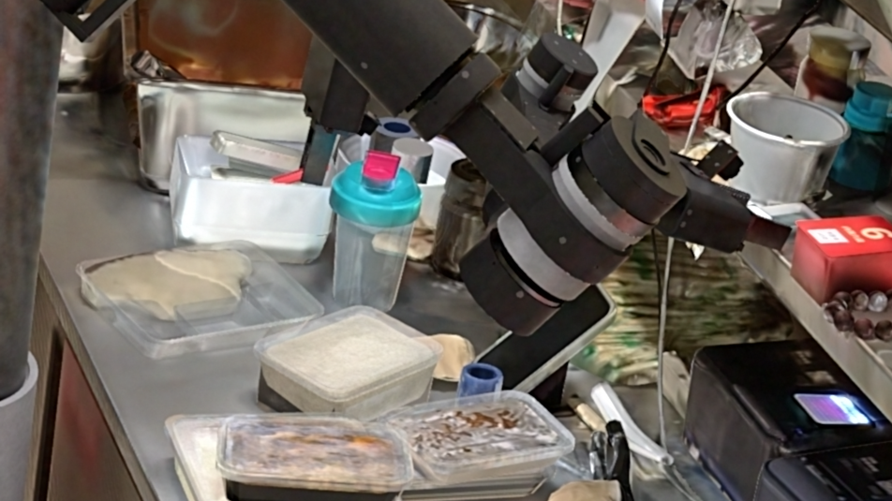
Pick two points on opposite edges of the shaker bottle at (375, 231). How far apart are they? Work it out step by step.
True span ≈ 7.6 cm
Edges: (337, 226), (411, 237)
Apparent span = √((411 - 337)² + (237 - 226)²) = 75 px
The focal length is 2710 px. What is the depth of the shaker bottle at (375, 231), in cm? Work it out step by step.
Distance from the camera = focal length · true span / apparent span = 2710 · 7.6 / 75 = 274.6 cm
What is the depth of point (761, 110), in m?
2.54
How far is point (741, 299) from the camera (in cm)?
285.2
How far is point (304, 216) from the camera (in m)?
2.84
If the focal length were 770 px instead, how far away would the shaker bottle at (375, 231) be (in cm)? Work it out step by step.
Distance from the camera = focal length · true span / apparent span = 770 · 7.6 / 75 = 78.0 cm
